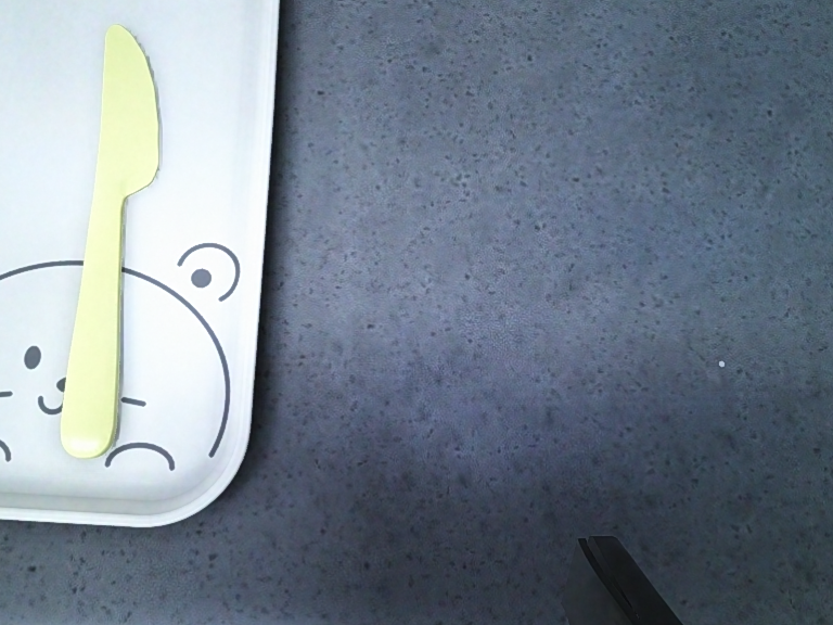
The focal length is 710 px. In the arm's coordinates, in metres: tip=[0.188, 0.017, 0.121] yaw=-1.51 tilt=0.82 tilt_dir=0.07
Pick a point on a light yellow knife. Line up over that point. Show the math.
Light yellow knife: pixel (85, 390)
Where the gripper would land: (298, 524)
Gap right in the image ≈ -0.073 m
Gap up in the image ≈ 0.045 m
Image right, in the arm's axes = (cos(yaw), sin(yaw)) = (cos(-1.51), sin(-1.51)) = (0.061, -0.998)
Image up, in the arm's axes = (-sin(yaw), cos(yaw)) = (0.998, 0.061)
Move = gap right · image right + gap up · image up = -0.073 · (0.061, -0.998) + 0.045 · (0.998, 0.061) = (0.040, 0.076) m
Goal = tip + move = (0.188, 0.017) + (0.040, 0.076) = (0.228, 0.093) m
Distance to move = √(0.040² + 0.076²) = 0.086 m
Lined up before moving (within 0.02 m)? 0.086 ≥ 0.02, so no
